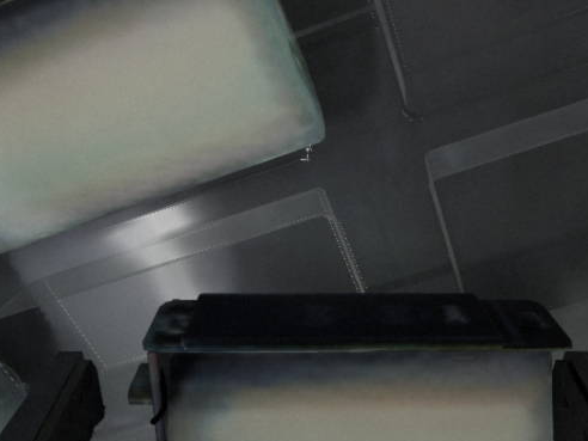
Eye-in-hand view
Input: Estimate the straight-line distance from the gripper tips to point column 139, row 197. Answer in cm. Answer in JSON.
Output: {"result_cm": 4.9}
